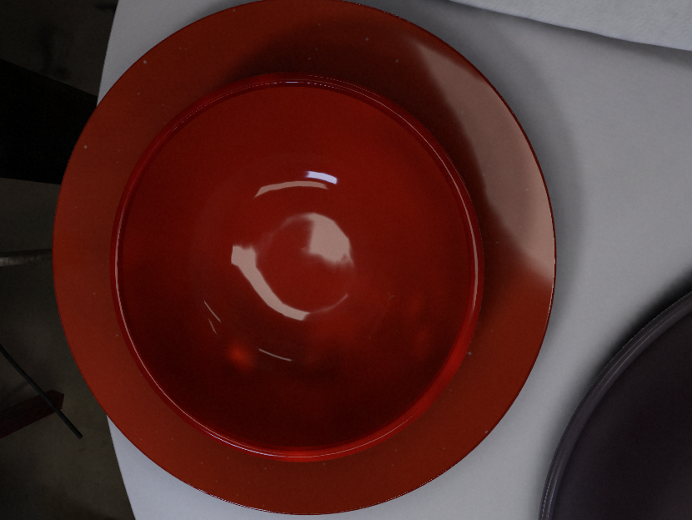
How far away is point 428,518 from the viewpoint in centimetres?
25.8

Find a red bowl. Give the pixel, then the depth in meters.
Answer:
(316, 238), 0.250 meters

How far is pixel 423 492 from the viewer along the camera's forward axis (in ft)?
0.846

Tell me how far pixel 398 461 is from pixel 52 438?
4.016 feet

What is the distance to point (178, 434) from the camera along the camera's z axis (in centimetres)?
25.6

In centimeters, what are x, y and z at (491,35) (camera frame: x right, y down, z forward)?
(7.1, -11.1, 23.7)

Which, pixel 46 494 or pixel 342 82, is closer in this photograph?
pixel 342 82

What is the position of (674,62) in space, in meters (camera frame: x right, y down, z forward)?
(0.150, -0.091, 0.225)

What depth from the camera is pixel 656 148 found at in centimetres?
22.9

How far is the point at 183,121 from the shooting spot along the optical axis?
0.204 m

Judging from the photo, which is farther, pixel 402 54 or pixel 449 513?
pixel 449 513

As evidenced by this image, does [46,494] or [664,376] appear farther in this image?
[46,494]

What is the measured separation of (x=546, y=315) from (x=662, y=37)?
12.7cm

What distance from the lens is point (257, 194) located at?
0.249 meters

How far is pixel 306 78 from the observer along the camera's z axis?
0.193m

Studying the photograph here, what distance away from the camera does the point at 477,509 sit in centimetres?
25.4

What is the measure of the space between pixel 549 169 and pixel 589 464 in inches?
5.20

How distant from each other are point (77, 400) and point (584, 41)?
49.45 inches
